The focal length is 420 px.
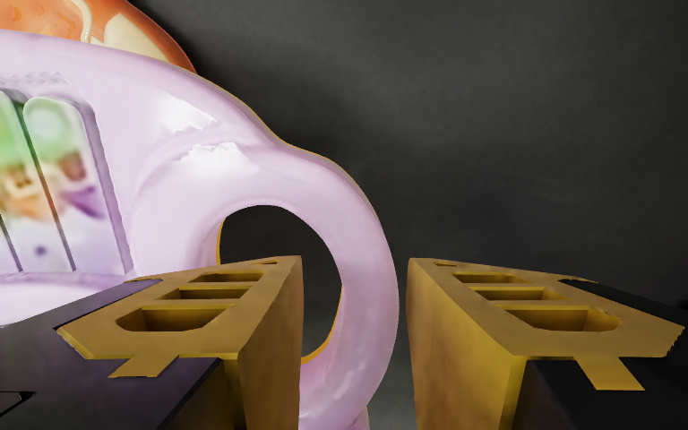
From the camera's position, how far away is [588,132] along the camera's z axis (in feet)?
0.599

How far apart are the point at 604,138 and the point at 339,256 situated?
155 mm

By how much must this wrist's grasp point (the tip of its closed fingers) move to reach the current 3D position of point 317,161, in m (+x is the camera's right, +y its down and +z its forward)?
(-0.008, -0.029, -0.007)

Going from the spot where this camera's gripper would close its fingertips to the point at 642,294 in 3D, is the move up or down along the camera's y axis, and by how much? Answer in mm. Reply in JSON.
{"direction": "down", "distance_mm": 24}

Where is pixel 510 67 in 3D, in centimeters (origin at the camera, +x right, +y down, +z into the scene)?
(6.9, -6.1, 17.2)

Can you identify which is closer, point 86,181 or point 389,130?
point 86,181

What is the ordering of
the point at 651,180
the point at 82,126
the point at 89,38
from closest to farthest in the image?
the point at 82,126 → the point at 89,38 → the point at 651,180

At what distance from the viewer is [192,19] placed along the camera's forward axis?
162 mm

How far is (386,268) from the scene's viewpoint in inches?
3.58

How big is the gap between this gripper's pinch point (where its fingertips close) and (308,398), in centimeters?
3.0

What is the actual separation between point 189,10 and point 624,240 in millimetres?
220

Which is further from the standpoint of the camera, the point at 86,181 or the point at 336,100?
the point at 336,100

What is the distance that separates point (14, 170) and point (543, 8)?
0.181 metres

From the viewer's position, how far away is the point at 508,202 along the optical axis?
193 millimetres

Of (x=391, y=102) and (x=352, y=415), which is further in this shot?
(x=391, y=102)

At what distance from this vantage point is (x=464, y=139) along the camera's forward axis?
0.182 metres

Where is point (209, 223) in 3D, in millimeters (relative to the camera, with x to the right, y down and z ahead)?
(-28, 2, 88)

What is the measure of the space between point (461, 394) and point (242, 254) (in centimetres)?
16.3

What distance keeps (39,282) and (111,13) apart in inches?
3.89

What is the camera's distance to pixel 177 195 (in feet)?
0.279

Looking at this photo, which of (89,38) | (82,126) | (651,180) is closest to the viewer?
(82,126)

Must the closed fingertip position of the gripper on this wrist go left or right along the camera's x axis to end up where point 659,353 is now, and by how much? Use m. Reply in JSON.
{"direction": "right", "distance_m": 0.023}

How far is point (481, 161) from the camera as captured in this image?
0.610 feet

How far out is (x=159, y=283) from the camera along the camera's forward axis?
0.208 feet

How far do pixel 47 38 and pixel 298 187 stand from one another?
56 millimetres

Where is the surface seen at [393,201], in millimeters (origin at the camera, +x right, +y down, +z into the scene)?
(23, -6, 191)

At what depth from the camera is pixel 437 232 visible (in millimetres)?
198
